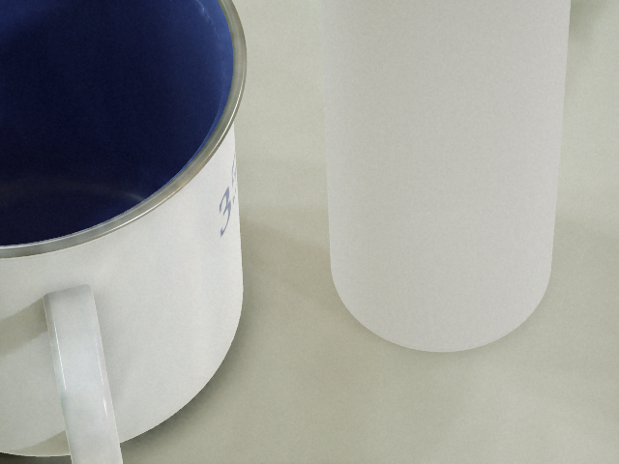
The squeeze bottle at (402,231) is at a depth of 50cm.
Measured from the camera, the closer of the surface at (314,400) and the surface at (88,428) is the surface at (88,428).
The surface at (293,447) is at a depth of 52cm.
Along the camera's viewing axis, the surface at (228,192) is 50cm out.
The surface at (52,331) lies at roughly 46cm from the camera.
